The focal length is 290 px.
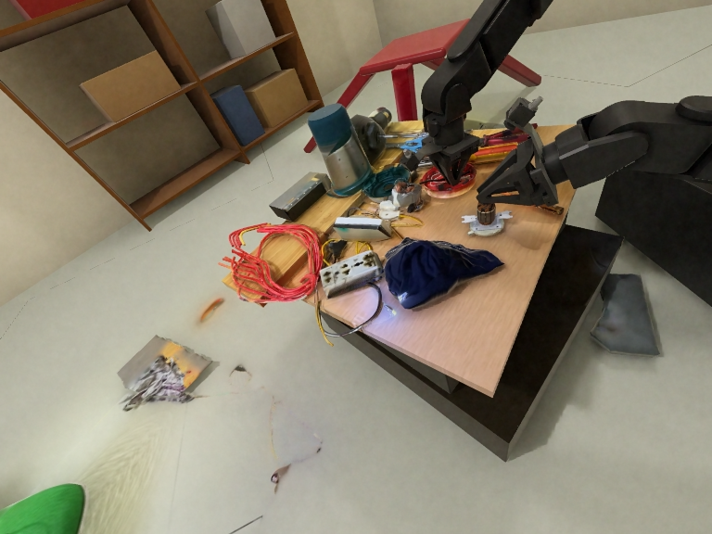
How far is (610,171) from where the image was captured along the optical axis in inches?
14.28

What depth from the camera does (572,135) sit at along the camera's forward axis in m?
0.37

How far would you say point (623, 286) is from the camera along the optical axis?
65.1cm

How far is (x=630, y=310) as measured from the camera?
0.61 metres

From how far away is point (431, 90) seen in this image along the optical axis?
501mm

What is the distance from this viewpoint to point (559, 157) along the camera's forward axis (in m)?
0.37

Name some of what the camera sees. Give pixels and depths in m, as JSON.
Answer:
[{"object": "white rectangular block", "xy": [348, 231], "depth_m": 0.602}, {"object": "blackened grey-white box", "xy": [336, 281], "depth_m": 0.513}, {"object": "navy cloth", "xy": [406, 274], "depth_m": 0.448}, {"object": "blue-grey jagged slab", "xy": [634, 338], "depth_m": 0.579}, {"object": "long grey black box", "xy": [286, 205], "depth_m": 0.698}]

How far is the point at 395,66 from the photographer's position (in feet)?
3.40

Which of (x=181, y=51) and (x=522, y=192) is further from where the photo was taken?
(x=181, y=51)

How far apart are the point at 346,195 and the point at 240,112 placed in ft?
5.82

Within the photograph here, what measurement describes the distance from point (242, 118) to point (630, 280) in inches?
88.42

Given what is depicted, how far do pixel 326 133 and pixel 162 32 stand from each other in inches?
69.50

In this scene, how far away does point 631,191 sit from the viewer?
2.277 ft

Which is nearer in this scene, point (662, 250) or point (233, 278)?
point (233, 278)

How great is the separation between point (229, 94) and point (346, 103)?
1051 millimetres

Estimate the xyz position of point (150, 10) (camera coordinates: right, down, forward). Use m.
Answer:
(-1.089, -1.360, 1.562)

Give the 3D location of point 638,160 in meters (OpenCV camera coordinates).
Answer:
(0.338, -0.127, 0.353)

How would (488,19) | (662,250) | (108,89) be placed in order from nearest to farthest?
(488,19) → (662,250) → (108,89)
